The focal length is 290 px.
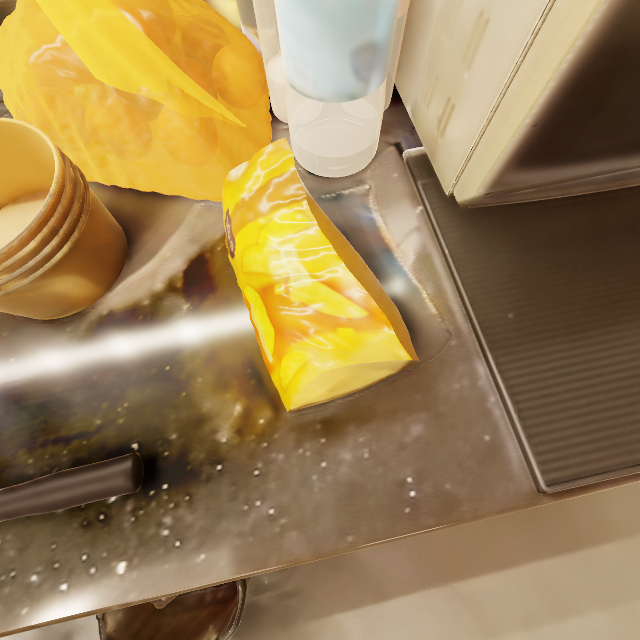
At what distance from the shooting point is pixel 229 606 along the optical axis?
1.961 ft

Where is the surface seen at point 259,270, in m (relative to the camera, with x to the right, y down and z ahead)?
(-0.045, -0.036, 0.212)

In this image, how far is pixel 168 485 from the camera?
0.21m

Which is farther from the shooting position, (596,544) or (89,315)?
(596,544)

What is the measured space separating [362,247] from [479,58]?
0.496 ft

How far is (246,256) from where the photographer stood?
0.738 feet

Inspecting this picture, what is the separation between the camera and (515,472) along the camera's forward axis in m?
0.21

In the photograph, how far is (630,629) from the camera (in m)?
0.73

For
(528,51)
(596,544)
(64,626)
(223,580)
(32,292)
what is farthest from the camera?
(596,544)

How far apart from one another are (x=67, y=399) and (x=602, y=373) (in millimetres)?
426

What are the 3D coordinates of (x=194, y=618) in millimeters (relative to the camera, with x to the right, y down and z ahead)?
(-258, 614, 590)

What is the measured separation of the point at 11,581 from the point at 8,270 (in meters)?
0.21

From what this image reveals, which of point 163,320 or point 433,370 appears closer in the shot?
point 433,370

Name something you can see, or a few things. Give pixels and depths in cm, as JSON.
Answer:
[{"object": "clear water bottle", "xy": [317, 61], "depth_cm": 20.6}, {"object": "bowl", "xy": [19, 275], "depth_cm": 19.3}, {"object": "yellow snack packet", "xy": [351, 321], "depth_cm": 18.8}]

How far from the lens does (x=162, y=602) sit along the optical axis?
23.08 inches

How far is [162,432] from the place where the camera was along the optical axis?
22.3 centimetres

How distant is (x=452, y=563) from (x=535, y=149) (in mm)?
1008

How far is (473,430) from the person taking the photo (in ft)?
0.71
